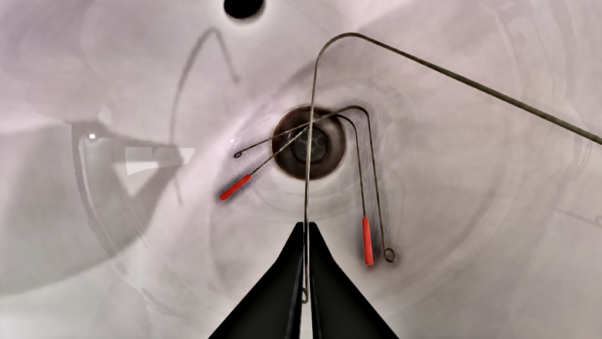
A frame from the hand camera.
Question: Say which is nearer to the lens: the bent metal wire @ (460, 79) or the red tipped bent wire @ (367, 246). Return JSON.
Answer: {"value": "bent metal wire"}

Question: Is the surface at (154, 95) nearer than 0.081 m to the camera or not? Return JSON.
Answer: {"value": false}

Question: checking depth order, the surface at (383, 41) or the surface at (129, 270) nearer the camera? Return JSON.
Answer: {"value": "surface at (129, 270)"}

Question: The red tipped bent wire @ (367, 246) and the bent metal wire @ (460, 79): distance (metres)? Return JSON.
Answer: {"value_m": 0.116}

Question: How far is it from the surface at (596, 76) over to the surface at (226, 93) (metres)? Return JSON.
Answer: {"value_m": 0.218}

